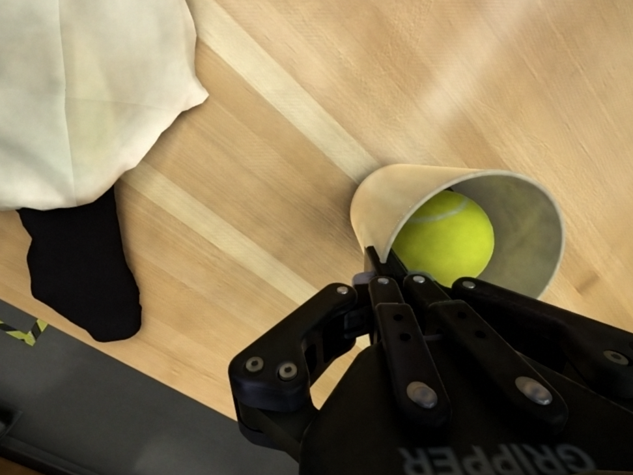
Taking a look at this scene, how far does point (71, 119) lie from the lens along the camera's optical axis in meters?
0.17

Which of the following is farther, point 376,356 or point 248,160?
point 248,160

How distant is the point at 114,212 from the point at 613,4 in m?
0.44

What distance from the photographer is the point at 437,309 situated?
3.82 inches

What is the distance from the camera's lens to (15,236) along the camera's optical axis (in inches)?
9.81

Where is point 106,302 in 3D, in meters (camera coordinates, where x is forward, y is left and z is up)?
(0.254, 0.191, -0.059)

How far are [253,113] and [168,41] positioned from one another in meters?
0.07

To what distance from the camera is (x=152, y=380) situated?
1.57m

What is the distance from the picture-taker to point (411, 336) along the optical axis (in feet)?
0.28

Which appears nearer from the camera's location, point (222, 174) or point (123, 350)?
point (222, 174)

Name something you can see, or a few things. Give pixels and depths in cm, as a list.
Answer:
- black shirt [74, 243]: 21.7 cm

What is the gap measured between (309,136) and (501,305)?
19.2 centimetres

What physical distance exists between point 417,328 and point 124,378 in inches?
77.72

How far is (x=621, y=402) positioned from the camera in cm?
7.8

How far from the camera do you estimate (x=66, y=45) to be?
0.15 m

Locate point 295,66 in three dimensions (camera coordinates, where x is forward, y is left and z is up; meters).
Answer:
(0.224, 0.017, 0.135)

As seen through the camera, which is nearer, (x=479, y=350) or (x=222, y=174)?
(x=479, y=350)

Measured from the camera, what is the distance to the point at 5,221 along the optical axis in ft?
0.80
